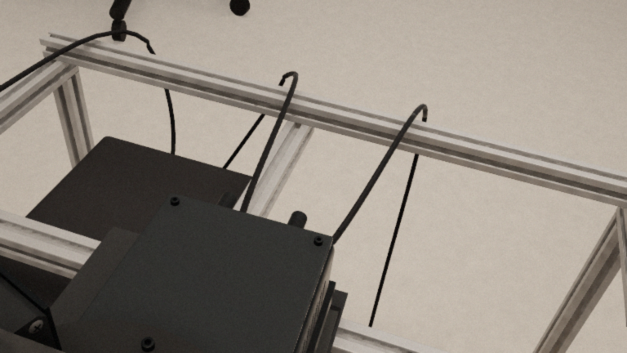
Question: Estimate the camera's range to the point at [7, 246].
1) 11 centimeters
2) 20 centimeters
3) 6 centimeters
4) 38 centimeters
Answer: 4

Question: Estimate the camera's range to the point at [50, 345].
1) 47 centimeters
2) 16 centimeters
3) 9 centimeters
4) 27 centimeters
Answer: 2

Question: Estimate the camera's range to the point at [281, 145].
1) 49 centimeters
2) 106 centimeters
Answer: 1

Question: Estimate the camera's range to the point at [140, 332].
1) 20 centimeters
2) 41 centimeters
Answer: 1

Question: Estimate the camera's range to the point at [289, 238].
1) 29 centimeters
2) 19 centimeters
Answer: 1

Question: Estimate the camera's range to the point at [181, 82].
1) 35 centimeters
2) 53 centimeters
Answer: 2

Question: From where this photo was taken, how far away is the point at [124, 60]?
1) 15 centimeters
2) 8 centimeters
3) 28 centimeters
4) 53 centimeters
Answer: 4

